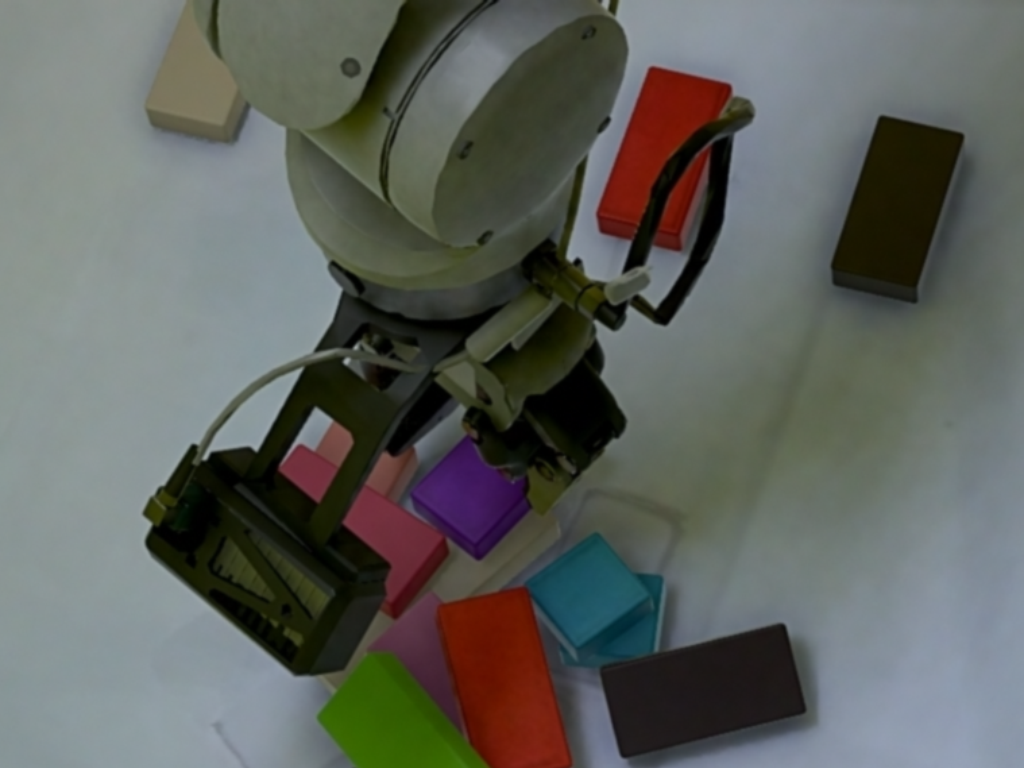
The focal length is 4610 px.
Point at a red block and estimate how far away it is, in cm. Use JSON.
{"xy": [526, 755], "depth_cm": 141.8}
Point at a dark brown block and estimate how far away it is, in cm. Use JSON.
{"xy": [891, 246], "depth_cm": 149.5}
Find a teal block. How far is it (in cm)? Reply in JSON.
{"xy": [599, 610], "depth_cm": 143.6}
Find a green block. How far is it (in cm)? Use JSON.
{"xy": [422, 743], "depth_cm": 140.9}
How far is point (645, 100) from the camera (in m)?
1.529
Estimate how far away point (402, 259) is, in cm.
127.1
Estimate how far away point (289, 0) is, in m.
1.180
